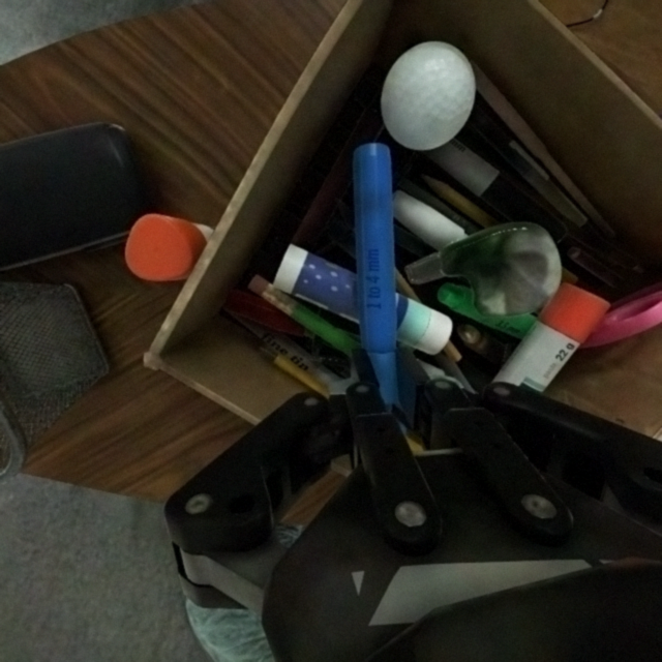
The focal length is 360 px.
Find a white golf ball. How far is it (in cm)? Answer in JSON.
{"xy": [427, 90], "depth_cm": 14.9}
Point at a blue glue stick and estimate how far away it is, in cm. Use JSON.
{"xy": [309, 270], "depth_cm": 17.1}
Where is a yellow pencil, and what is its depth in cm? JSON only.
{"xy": [475, 210], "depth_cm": 20.0}
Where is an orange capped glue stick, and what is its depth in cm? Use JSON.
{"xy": [546, 348], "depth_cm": 20.7}
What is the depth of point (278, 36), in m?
0.219
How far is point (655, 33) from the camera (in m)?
1.090
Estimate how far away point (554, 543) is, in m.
0.066
